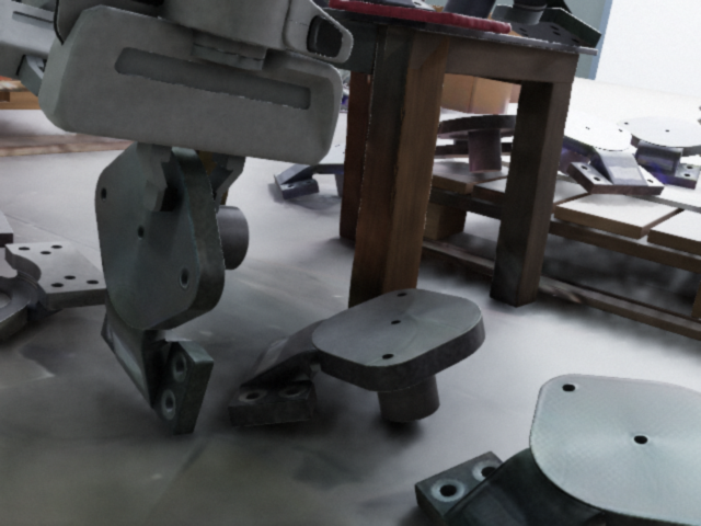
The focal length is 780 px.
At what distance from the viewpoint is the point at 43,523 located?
1.516ft

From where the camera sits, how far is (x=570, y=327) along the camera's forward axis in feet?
3.032

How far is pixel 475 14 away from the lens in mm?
858

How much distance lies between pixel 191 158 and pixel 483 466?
288 millimetres

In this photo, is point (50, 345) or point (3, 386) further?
point (50, 345)

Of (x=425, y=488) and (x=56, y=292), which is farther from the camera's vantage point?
(x=56, y=292)

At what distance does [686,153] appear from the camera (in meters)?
1.370

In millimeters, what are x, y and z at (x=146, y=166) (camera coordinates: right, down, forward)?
(-132, -63, 507)

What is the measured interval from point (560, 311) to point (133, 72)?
0.664 meters

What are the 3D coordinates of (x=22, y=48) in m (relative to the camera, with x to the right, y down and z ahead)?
(-0.279, -0.182, 0.668)

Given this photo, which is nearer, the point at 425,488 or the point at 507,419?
the point at 425,488

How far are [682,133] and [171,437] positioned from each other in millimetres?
1168

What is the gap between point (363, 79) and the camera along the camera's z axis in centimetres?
109.4

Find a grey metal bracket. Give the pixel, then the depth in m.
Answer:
(172, 283), 0.521 m

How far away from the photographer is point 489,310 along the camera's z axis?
940 millimetres

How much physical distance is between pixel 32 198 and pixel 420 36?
0.690 meters

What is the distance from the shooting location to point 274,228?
3.806 ft

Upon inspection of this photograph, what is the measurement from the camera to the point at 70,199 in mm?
1154
